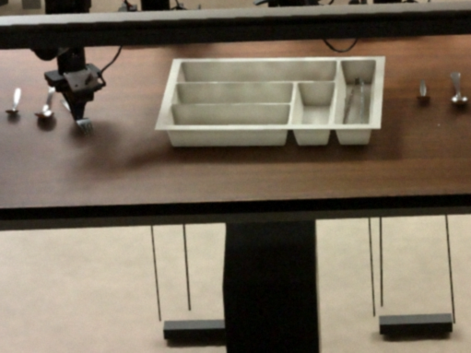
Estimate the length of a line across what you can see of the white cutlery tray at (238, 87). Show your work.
Physical size ~ 43.3 cm
Edges: (162, 103), (382, 100)
Size in the image = sqrt((382 - 162)**2 + (103 - 100)**2) = 220 px
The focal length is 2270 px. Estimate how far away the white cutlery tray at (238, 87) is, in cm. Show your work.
Distance from the camera = focal length * physical size / size in the image = 2270 * 43.3 / 220 = 446.8 cm
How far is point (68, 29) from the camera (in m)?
3.949
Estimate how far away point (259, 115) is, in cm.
445.0
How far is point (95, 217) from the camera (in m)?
4.256
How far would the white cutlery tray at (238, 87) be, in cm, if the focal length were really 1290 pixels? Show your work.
Distance from the camera = focal length * physical size / size in the image = 1290 * 43.3 / 220 = 253.9 cm
